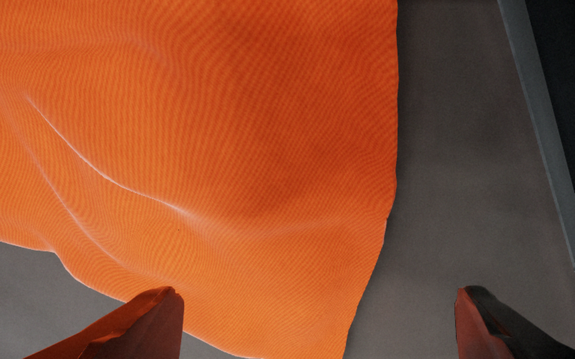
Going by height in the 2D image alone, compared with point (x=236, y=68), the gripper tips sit lower.
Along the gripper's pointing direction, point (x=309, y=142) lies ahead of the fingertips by 3 centimetres.
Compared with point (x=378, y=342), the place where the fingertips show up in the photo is higher.
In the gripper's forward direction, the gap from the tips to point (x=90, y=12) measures 4 centimetres.
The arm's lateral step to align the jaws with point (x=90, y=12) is 5 centimetres left.
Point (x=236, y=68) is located 5 centimetres from the end effector's fingertips.
